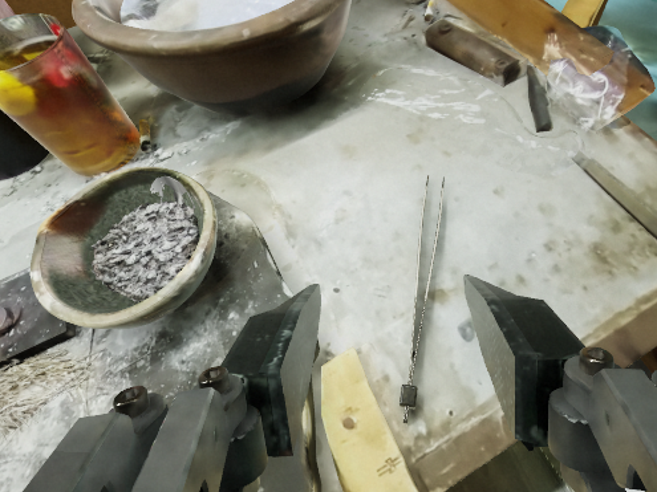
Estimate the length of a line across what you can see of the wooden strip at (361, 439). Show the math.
Real span: about 3.4 cm
Edge pixels: (332, 453), (390, 427)
Span in the image = sqrt((390 - 332)^2 + (453 - 427)^2) = 64 px
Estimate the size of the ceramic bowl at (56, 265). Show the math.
Real span: about 9.9 cm
Edge pixels: (33, 248), (215, 248)
Span in the image = 215 - 33 = 182 px
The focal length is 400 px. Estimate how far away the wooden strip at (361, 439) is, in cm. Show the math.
Depth = focal length * real span / span in the image = 400 * 3.4 / 64 = 21.2 cm
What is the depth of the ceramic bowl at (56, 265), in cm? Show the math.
Depth = focal length * real span / span in the image = 400 * 9.9 / 182 = 21.8 cm
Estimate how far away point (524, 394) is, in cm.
7.9
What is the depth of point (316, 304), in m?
0.129
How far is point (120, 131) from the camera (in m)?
0.339
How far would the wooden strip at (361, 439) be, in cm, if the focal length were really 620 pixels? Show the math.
Depth = focal length * real span / span in the image = 620 * 3.4 / 64 = 32.9 cm
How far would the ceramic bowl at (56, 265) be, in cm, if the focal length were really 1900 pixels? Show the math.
Depth = focal length * real span / span in the image = 1900 * 9.9 / 182 = 103.4 cm
